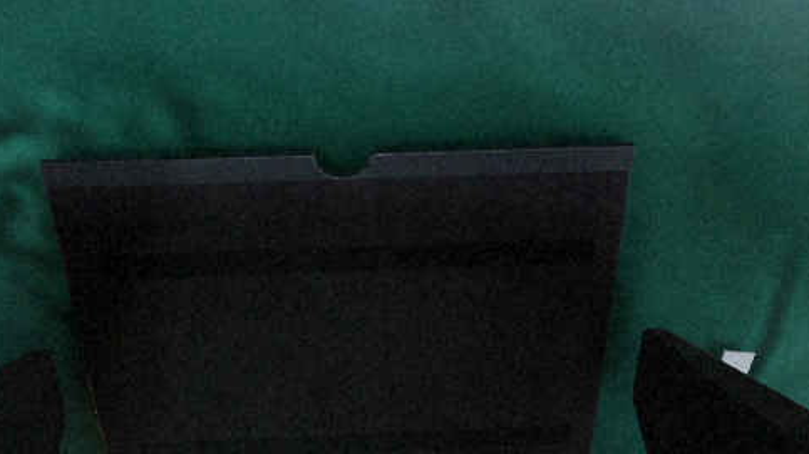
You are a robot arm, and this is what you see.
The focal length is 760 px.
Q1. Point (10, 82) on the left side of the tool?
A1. yes

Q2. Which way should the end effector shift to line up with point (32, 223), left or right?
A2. left

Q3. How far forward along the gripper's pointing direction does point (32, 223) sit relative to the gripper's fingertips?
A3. approx. 0.7 centimetres

